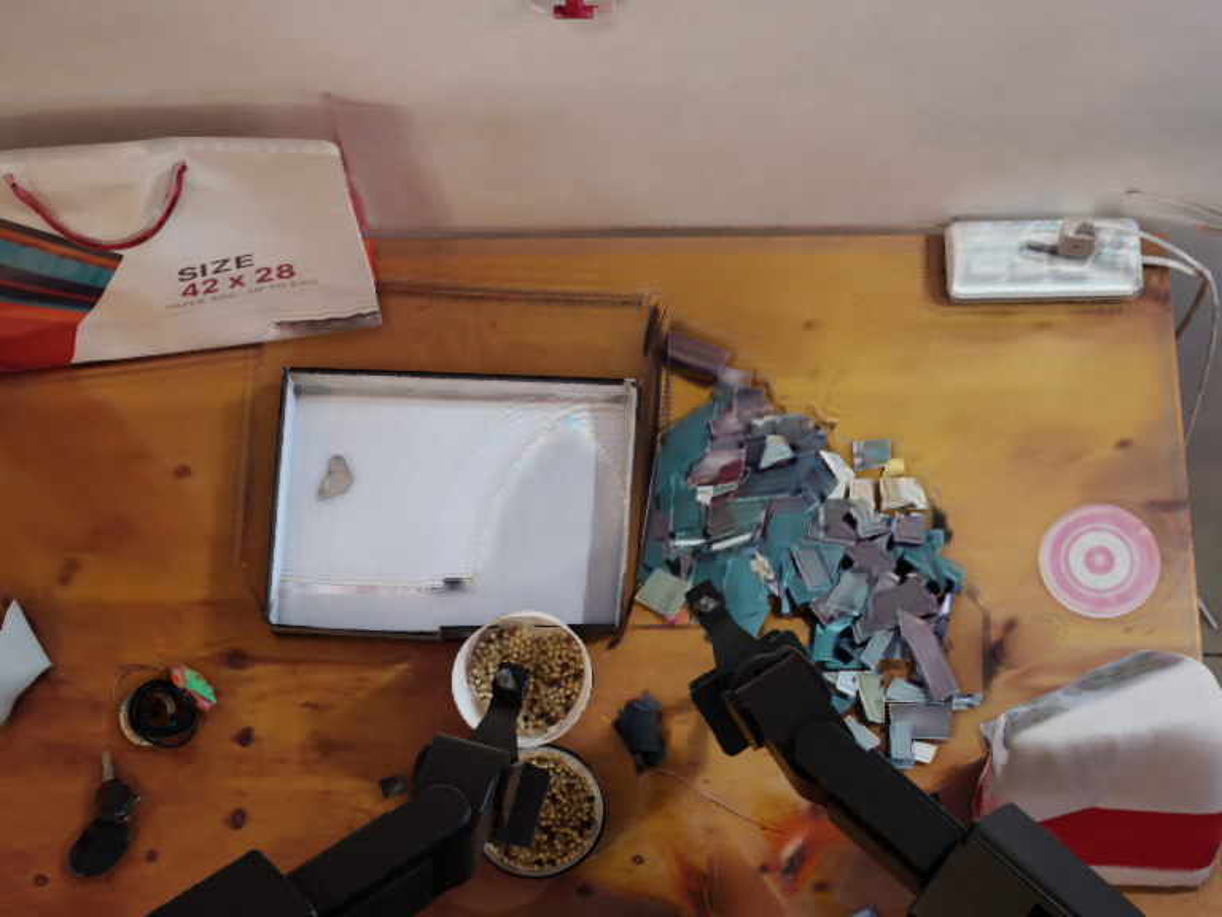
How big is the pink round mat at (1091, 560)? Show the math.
True size ~ 10.7 cm
Edge pixels: (1039, 560), (1159, 560)
Size in pixels = 1159 - 1039 = 120 px
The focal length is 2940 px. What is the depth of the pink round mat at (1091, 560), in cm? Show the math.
Distance = focal length * true size / size in pixels = 2940 * 10.7 / 120 = 262.1 cm
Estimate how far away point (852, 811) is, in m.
2.297
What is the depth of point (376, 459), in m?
2.674
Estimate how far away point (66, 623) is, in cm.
263.0
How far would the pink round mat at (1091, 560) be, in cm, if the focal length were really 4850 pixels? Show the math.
Distance = focal length * true size / size in pixels = 4850 * 10.7 / 120 = 432.5 cm
